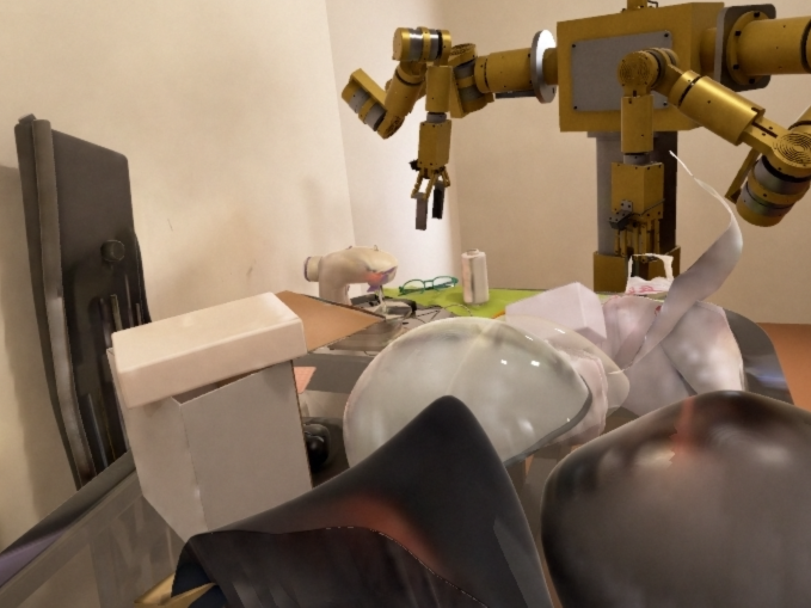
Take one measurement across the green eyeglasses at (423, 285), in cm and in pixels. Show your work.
Physical span ~ 13.9 cm
Edge pixels: (398, 289), (458, 281)
Apparent span = sqrt((458 - 398)**2 + (289 - 281)**2) = 61 px
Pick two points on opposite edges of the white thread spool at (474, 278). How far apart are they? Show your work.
Physical span ~ 11.9 cm
Edge pixels: (472, 249), (476, 305)
Apparent span = sqrt((476 - 472)**2 + (305 - 249)**2) = 56 px
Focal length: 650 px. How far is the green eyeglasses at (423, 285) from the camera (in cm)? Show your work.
Depth = focal length * physical span / apparent span = 650 * 13.9 / 61 = 148.1 cm
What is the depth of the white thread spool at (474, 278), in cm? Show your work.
Depth = focal length * physical span / apparent span = 650 * 11.9 / 56 = 138.1 cm
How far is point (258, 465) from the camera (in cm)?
69.4
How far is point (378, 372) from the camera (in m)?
0.692
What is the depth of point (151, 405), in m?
0.699
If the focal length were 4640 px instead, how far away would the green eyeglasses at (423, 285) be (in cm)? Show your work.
Depth = focal length * physical span / apparent span = 4640 * 13.9 / 61 = 1057.3 cm
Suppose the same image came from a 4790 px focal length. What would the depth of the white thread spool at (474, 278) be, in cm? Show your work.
Depth = focal length * physical span / apparent span = 4790 * 11.9 / 56 = 1017.9 cm
